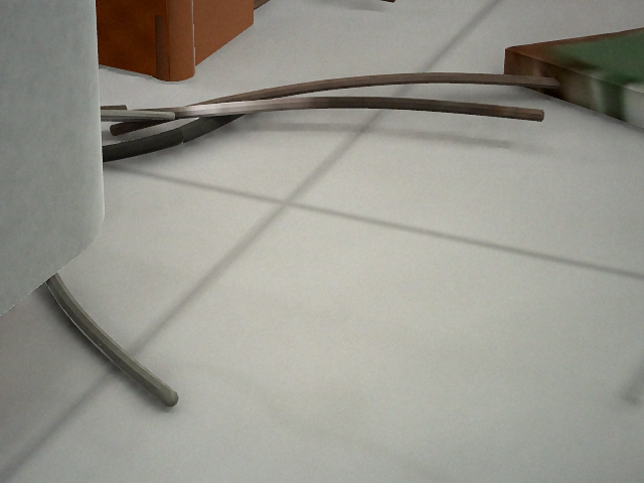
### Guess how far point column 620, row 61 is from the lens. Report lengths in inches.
34.2

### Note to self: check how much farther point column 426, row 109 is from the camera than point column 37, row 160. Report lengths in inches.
8.5

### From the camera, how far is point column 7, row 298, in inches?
24.7

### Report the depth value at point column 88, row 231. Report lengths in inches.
25.9

